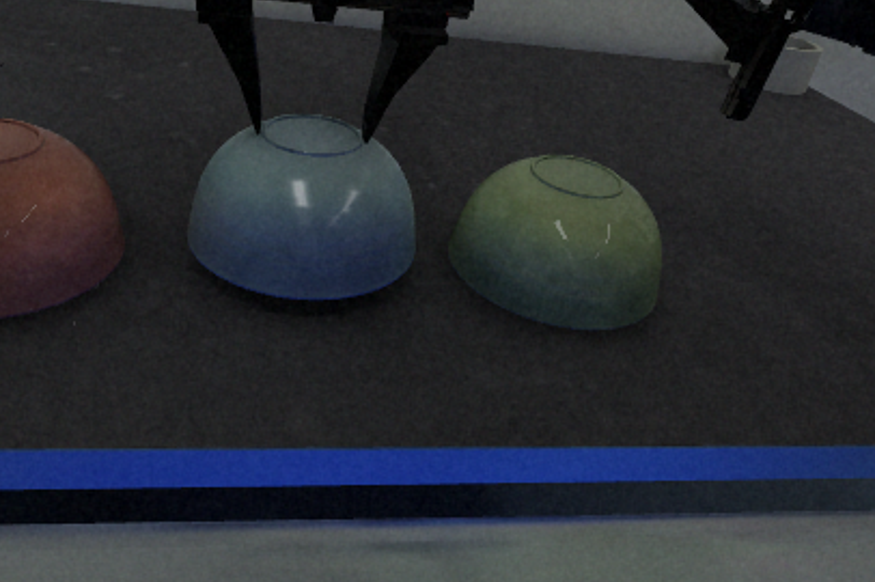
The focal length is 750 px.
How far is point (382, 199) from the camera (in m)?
0.441
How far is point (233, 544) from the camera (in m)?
0.305
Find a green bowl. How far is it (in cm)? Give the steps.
Location: (554, 259)
Edges: (472, 196), (657, 288)
Apparent span = sqrt((657 - 472)^2 + (288 - 196)^2) = 207 px
Physical span: about 13.3 cm
Depth = focal length * physical span / apparent span = 750 * 13.3 / 207 = 48.2 cm
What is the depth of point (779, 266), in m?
0.586
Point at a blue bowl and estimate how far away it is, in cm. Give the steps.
Location: (292, 177)
Edges: (191, 206), (413, 206)
Apparent span = 413 - 191 = 222 px
Physical span: about 13.3 cm
Depth = focal length * physical span / apparent span = 750 * 13.3 / 222 = 44.9 cm
